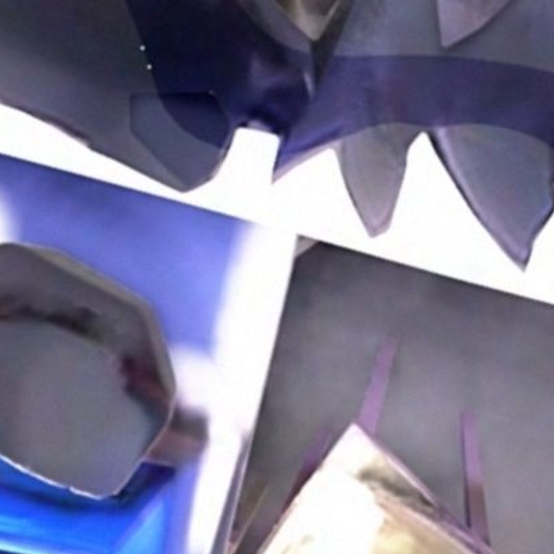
point (429, 7) distance from viewpoint ... 37 centimetres
estimated depth of point (35, 510) ... 86 centimetres
depth of point (127, 123) ... 51 centimetres
distance point (429, 7) to point (35, 510) ... 78 centimetres
point (349, 131) camera range ... 46 centimetres
larger camera distance point (426, 204) or point (10, 301) ... point (10, 301)
